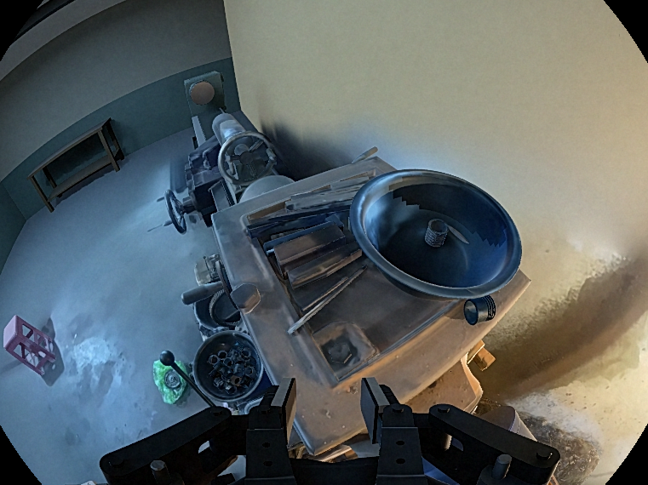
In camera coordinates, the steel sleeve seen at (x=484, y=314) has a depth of 214mm.
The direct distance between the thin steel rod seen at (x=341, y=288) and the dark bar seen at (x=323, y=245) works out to 54mm.
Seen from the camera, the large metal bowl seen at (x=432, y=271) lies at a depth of 289mm.
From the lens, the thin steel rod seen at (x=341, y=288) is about 275mm away.
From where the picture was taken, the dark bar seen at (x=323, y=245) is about 291mm away.
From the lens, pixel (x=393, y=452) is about 53mm away.
